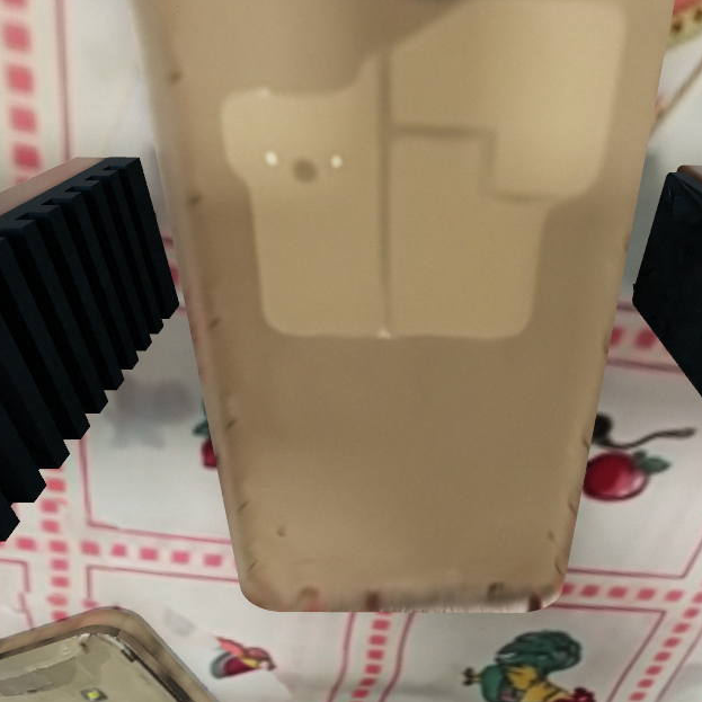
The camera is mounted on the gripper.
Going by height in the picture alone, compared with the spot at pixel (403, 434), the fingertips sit higher.
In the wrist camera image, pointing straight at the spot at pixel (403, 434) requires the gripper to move down.
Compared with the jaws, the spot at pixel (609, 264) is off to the right.
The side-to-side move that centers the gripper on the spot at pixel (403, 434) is 0.1cm to the left.
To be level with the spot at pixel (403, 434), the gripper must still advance 0.6cm.
